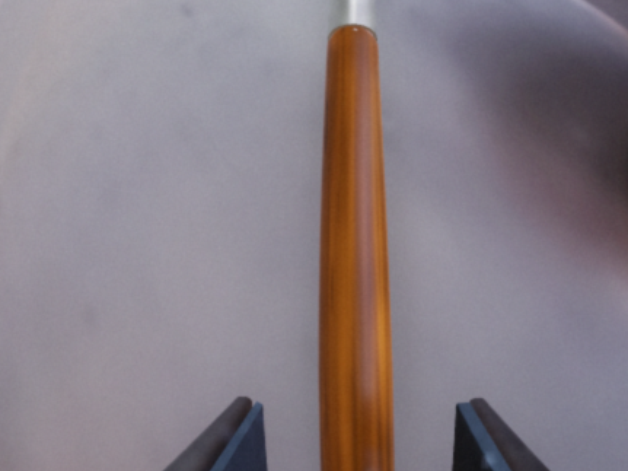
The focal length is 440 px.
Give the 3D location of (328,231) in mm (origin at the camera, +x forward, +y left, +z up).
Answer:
(129, -4, 1)

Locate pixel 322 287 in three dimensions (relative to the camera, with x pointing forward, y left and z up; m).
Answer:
(0.127, -0.002, -0.015)

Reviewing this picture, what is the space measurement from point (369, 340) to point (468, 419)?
39 mm

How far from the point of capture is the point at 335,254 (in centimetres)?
12.6

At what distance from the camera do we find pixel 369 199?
0.129 meters

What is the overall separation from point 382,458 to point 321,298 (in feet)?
0.160

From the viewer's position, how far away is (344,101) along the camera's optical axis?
0.138m

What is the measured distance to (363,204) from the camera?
0.128 m

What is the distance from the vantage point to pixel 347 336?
0.118 metres

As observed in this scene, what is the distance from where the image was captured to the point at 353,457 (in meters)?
0.109

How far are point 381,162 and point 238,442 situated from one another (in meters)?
0.093

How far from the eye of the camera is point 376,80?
0.145 m

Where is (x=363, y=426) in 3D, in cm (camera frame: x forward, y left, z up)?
(11.1, -1.2, -5.1)

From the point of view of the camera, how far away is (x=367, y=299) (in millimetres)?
121

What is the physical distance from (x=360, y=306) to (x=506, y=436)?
0.056 m

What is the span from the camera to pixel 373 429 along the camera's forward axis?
0.364 feet
